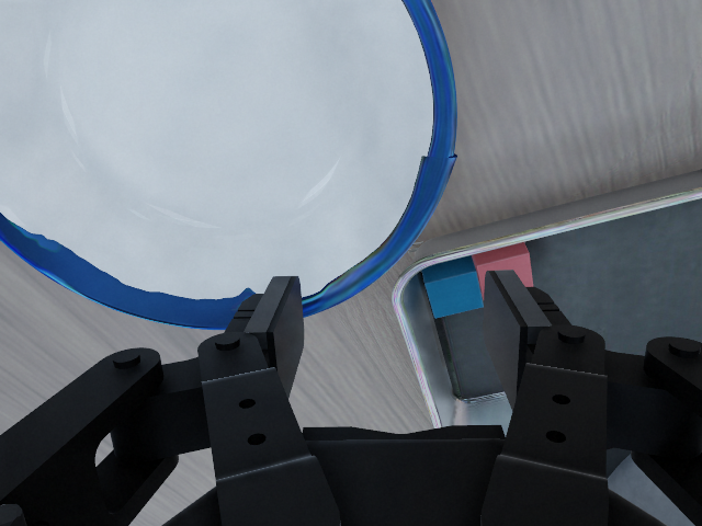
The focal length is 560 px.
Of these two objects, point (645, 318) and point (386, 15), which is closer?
point (386, 15)

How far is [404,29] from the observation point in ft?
0.47

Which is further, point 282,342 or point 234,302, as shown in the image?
point 234,302

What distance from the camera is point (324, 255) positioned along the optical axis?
0.640 ft

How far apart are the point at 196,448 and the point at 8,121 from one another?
117 mm

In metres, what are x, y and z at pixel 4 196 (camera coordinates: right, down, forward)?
(-0.104, -0.020, 0.167)

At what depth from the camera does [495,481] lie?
62 mm

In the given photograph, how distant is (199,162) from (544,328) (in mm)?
130

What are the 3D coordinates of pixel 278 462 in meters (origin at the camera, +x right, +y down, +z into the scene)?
(-0.009, 0.025, 0.070)

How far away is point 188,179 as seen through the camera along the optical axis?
0.20 metres

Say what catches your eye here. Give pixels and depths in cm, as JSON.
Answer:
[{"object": "grey tray", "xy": [478, 237], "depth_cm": 21.2}]

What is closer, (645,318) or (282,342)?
(282,342)

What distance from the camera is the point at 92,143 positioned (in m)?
0.18

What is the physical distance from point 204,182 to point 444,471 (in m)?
0.15

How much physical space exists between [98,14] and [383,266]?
11.3cm

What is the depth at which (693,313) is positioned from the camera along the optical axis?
25.9 cm

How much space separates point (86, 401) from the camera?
9.5 cm

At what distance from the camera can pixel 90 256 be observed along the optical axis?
0.19 m
